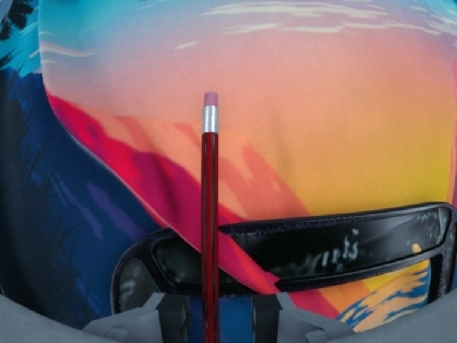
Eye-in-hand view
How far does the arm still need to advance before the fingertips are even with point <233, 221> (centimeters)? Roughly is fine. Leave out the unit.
5

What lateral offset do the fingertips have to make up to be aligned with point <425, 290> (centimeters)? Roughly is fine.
right 18

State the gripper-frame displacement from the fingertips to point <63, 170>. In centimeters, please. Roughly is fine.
left 12, then up 6, then forward 5

